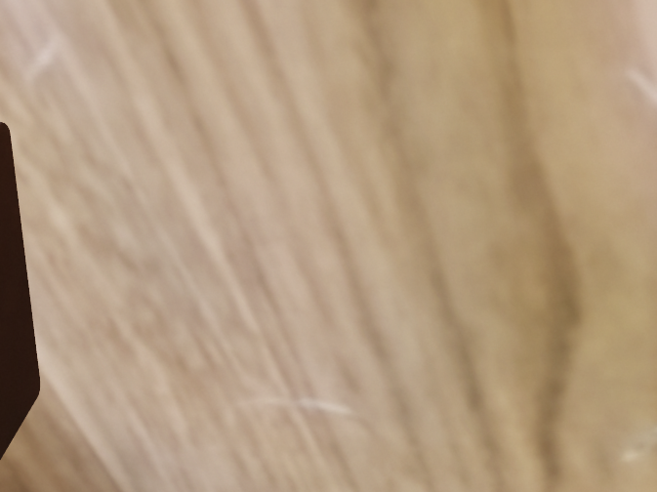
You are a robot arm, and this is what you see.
From the camera, how far is the spot at x=209, y=184 (centimeters)? No need to be exact. Write numbers in words. Answer: twenty centimetres
Estimate how far from the lens the spot at x=37, y=254 is. (in centimeters) No need to be exact. Write numbers in words. Answer: twenty-one centimetres
the spot at x=214, y=103 vs the spot at x=340, y=400, which is further away Answer: the spot at x=340, y=400
Tell me how far it is between the spot at x=20, y=19 and the spot at x=202, y=221. (in centimeters) No need to be exact. Write numbers in words. Answer: four centimetres
Need depth of the spot at x=202, y=221 from the camera. (in centimeters) No need to be exact. Write numbers in words. Answer: twenty-one centimetres
Could you work out the distance between the spot at x=37, y=254 and the spot at x=340, y=400 (centimeters)? No need to be exact. Write numbers in words. Answer: five centimetres
How do the spot at x=20, y=19 and the spot at x=391, y=408 compare, which is closer to the camera? Answer: the spot at x=20, y=19
